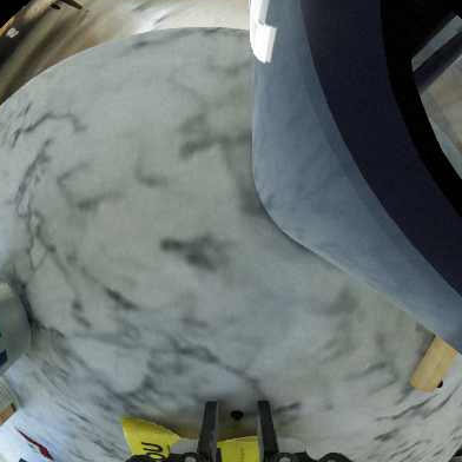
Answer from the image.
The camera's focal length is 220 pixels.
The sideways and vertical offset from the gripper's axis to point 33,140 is 13.2 centimetres left and 16.5 centimetres up.
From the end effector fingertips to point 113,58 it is 22.3 centimetres.
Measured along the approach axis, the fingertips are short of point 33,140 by 0.5 centimetres.
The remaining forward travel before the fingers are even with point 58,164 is 0.5 centimetres.
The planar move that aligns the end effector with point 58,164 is 10.2 centimetres left and 14.2 centimetres up.
